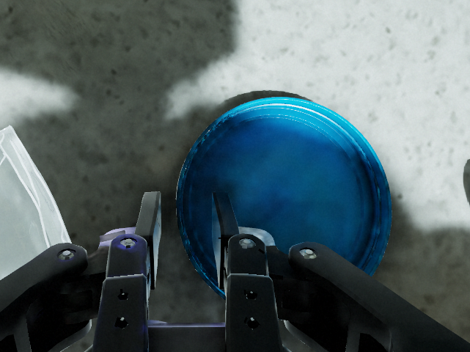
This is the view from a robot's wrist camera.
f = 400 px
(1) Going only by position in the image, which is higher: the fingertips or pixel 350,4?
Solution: In the image, pixel 350,4 appears higher than the fingertips.
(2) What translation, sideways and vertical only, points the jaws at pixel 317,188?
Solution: Approximately 0.061 m to the right and 0.004 m up.
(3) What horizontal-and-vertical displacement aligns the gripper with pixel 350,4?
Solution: 0.085 m to the right and 0.088 m up to line up with pixel 350,4.
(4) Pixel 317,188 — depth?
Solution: Pixel 317,188 sits about 0.189 m away.
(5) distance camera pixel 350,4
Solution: 0.207 m.
